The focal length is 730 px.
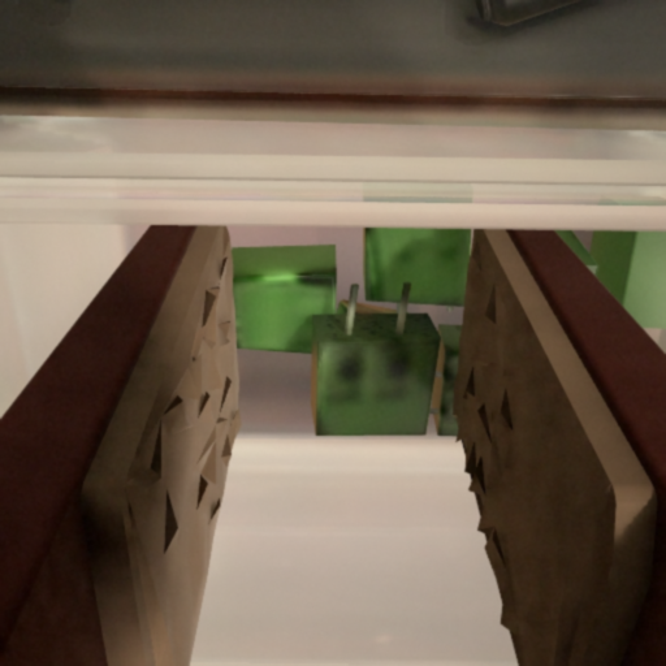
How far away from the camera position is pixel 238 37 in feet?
0.247

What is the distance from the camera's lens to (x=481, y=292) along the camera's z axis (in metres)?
0.063

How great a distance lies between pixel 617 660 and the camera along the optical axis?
3.8cm

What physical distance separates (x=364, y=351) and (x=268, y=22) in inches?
1.38

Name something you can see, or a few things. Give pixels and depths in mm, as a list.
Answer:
- green terminal [388,373]: 76 mm

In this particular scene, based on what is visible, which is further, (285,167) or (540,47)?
(540,47)

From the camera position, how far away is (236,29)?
0.246 ft

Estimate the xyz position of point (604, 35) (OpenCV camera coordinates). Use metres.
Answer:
(0.028, -0.031, 0.076)

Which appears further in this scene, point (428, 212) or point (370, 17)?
point (370, 17)

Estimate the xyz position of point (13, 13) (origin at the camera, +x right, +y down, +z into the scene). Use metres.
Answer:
(-0.032, -0.032, 0.074)

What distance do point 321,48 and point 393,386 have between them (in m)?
0.036

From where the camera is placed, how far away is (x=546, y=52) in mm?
76

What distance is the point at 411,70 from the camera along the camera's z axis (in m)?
0.077

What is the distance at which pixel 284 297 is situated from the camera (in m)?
0.080

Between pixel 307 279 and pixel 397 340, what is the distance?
0.039 feet

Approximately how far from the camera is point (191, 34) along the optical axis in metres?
0.075

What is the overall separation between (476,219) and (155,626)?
0.029m
